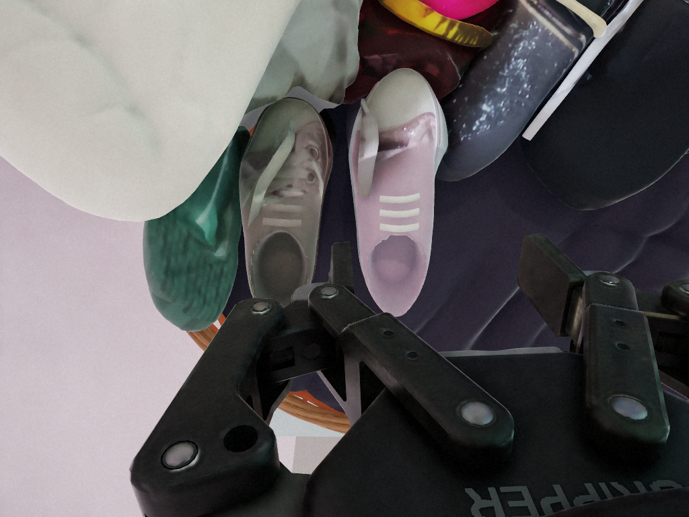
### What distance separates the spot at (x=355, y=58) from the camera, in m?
0.239 meters

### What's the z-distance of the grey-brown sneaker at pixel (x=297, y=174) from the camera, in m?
0.251 meters

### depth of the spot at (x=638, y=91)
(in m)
0.244 meters

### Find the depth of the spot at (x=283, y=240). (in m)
0.284 meters

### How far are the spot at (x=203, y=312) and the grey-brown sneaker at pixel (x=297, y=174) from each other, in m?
0.163 meters

